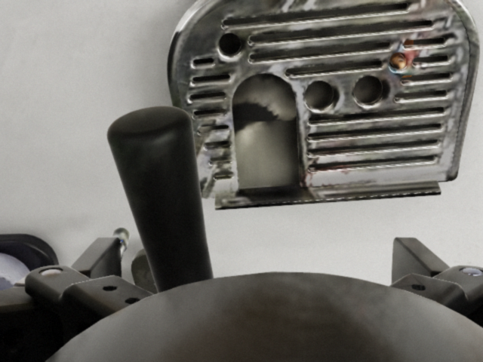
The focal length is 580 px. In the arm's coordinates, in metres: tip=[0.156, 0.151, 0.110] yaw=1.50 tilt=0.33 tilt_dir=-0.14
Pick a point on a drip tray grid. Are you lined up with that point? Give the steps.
Drip tray grid: pixel (441, 15)
Where the gripper would land: (255, 79)
Error right in the picture ≈ 0.107 m
Error up in the picture ≈ 0.043 m
Picture right, in the arm's axes = (cos(yaw), sin(yaw)) = (cos(1.50), sin(1.50)) = (0.071, 0.997)
Picture up, in the arm's axes = (-sin(yaw), cos(yaw)) = (-0.997, 0.071)
Move = error right × picture right + error up × picture up = 0.107 × (0.071, 0.997) + 0.043 × (-0.997, 0.071) = (-0.035, 0.110) m
Target = tip + move = (0.156, 0.151) + (-0.035, 0.110) = (0.121, 0.261) m
Length of the move = √((-0.035)² + 0.110²) = 0.115 m
Lined up (within 0.02 m)? 0.115 ≥ 0.02, so no
